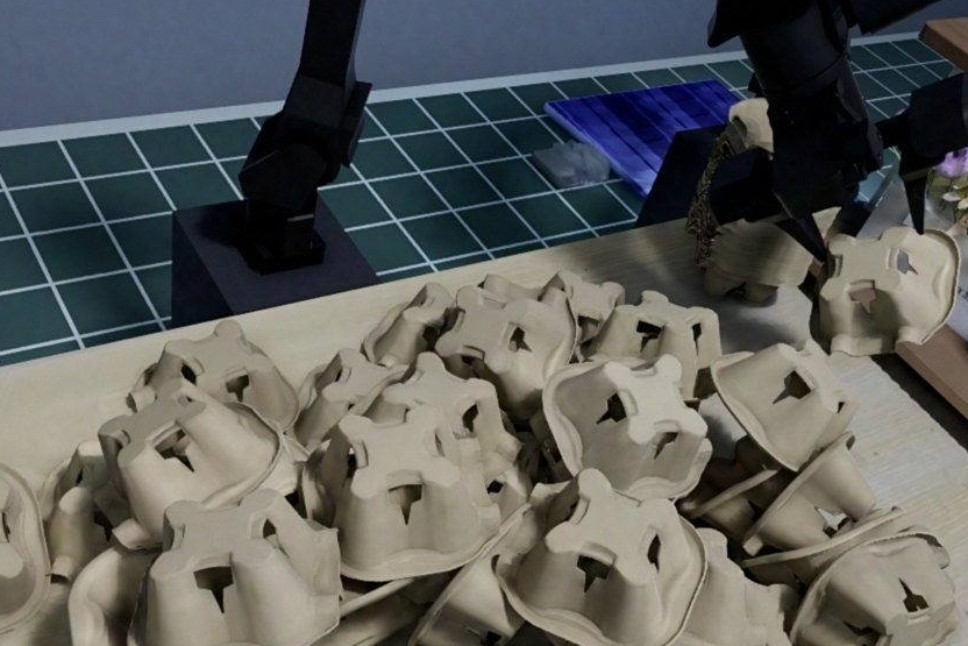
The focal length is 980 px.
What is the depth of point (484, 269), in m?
0.901
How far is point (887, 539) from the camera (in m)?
0.638
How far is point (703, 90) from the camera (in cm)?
189.5
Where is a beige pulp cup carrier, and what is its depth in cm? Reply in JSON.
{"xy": [919, 316], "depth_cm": 72.3}
